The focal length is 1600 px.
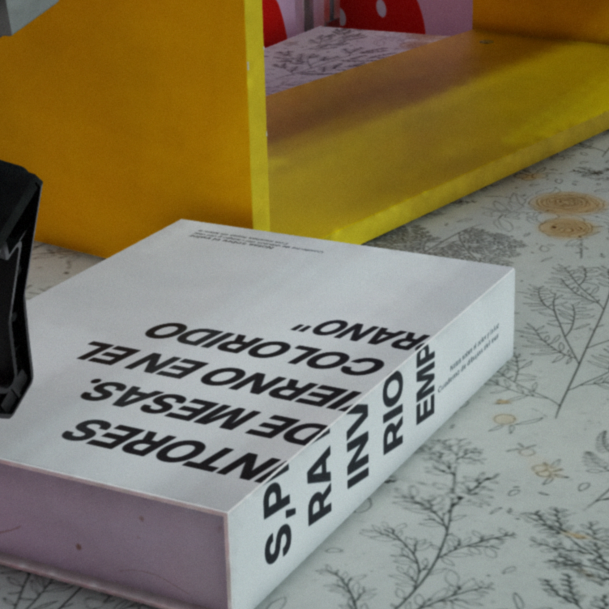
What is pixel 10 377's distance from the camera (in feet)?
1.419

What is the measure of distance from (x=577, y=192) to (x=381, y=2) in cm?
52.1

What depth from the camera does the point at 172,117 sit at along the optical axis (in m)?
0.699

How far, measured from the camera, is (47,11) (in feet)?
2.385

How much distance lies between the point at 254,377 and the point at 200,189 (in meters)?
0.195

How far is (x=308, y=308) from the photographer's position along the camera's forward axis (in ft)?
1.907

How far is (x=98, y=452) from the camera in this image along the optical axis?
47.5 centimetres

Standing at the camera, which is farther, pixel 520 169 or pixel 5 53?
pixel 520 169

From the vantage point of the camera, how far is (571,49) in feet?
3.610

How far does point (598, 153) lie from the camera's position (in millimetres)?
904

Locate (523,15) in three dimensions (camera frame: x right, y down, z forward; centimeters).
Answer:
(15.7, -20.7, 114.7)

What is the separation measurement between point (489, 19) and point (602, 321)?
54.3 centimetres

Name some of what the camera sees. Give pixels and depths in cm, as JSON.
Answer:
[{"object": "white book", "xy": [217, 338], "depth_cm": 55.6}]

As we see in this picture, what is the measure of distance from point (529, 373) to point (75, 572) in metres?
0.213

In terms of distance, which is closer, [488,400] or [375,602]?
[375,602]

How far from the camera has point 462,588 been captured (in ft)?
1.542

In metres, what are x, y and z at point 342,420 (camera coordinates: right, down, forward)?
(0.012, 0.036, 0.496)

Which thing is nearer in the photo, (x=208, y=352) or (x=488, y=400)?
(x=208, y=352)
